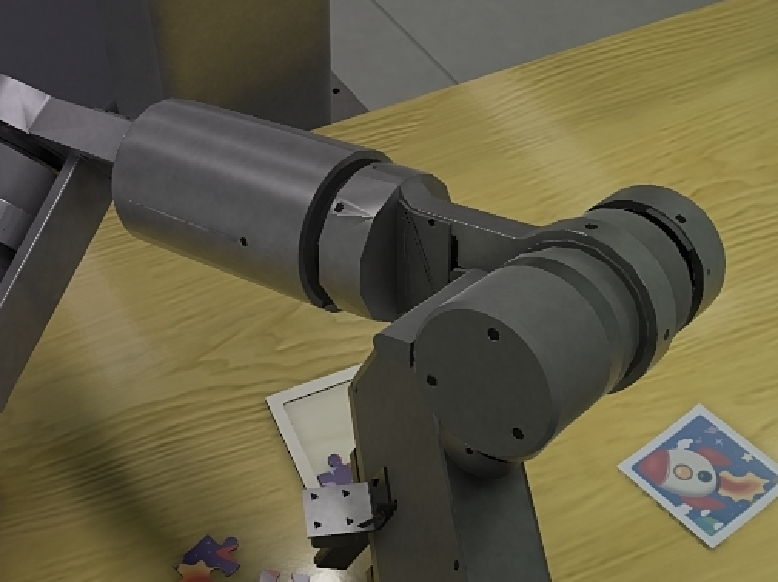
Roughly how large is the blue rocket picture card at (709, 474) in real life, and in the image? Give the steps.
Real span ≈ 7.5 cm
Edge pixels: (661, 433), (754, 514)
Apparent span = √((754 - 661)² + (514 - 433)²) = 123 px
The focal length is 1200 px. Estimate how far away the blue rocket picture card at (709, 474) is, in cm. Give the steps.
Depth = focal length · real span / apparent span = 1200 · 7.5 / 123 = 73.2 cm
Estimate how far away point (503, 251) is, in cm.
43.7
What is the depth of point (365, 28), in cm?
212.5
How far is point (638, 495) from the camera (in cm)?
75.4
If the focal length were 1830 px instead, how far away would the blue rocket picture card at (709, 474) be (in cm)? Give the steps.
Depth = focal length · real span / apparent span = 1830 · 7.5 / 123 = 111.6 cm
